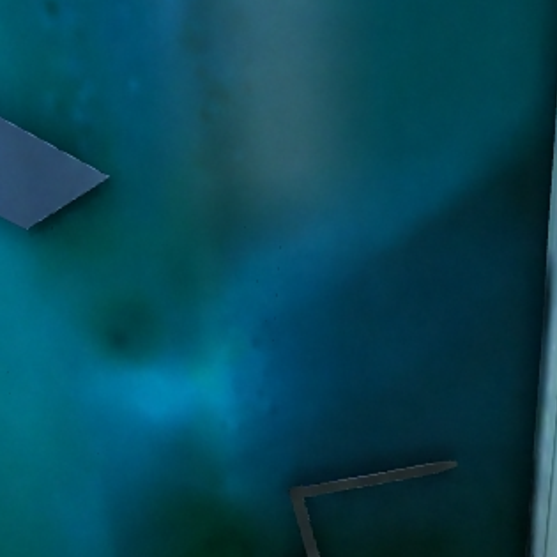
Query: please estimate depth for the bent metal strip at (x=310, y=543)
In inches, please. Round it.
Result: The bent metal strip at (x=310, y=543) sits about 5 inches away.
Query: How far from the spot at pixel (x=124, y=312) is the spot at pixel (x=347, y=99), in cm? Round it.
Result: About 7 centimeters.
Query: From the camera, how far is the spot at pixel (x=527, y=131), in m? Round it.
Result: That's 0.12 meters.
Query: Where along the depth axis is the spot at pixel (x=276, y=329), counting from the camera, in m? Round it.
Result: Somewhere near 0.13 meters.
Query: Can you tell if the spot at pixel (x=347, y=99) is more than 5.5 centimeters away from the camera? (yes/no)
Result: Yes.
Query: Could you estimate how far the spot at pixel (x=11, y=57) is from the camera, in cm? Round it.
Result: Around 13 centimeters.
